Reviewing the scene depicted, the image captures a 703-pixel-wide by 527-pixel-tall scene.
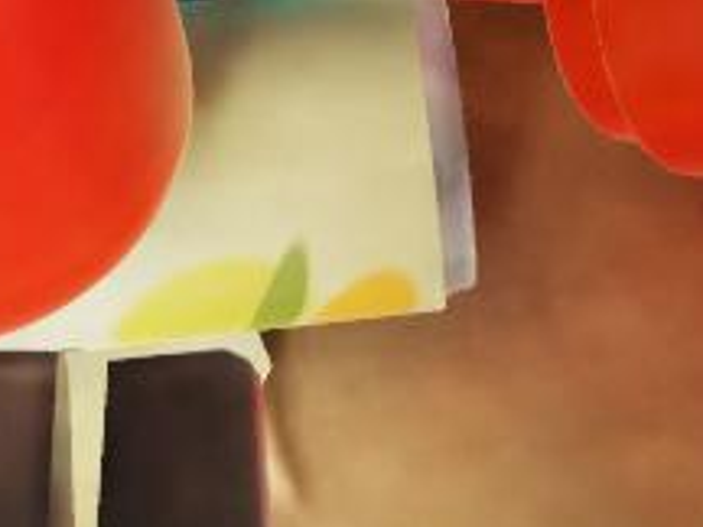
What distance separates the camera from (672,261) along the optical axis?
0.606ft

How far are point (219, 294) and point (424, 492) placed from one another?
0.03 m

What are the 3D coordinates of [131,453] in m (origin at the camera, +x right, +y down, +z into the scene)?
(-0.009, 0.008, 0.083)

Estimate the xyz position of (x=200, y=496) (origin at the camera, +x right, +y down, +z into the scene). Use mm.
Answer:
(-6, 9, 81)

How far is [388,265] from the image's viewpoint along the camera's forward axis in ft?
0.57

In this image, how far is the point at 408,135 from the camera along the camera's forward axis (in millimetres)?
170

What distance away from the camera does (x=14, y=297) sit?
0.15 meters

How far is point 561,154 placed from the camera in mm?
195

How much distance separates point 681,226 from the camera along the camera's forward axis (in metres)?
0.19

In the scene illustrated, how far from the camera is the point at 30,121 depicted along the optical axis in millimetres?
139

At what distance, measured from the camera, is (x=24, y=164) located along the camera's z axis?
14.2 cm

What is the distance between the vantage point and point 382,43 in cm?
17.2

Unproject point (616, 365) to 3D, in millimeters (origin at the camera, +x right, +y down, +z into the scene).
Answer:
(23, 9, 183)
